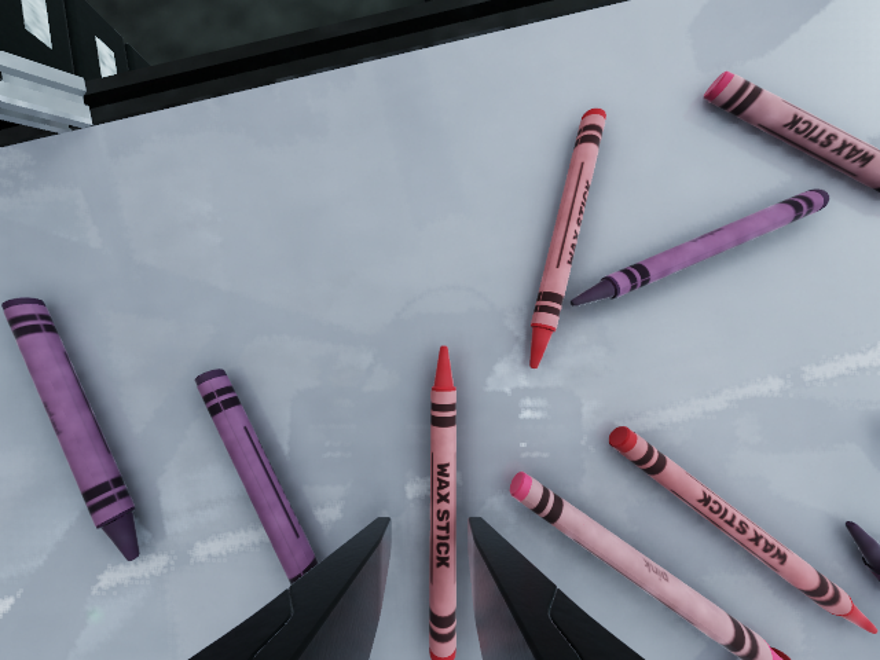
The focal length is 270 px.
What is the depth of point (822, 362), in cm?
9.2
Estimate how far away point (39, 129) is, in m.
0.101
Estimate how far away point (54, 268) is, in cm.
9.6
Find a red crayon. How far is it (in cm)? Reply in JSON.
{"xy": [440, 437], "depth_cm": 8.3}
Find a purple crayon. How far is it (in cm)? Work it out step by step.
Location: (677, 261)
Edge pixels: (570, 304), (828, 193)
Size in pixels = sqrt((828 - 570)^2 + (304 - 193)^2) = 281 px
True size: about 9.3 cm
Depth = focal length * true size / size in pixels = 270 * 9.3 / 281 = 8.9 cm
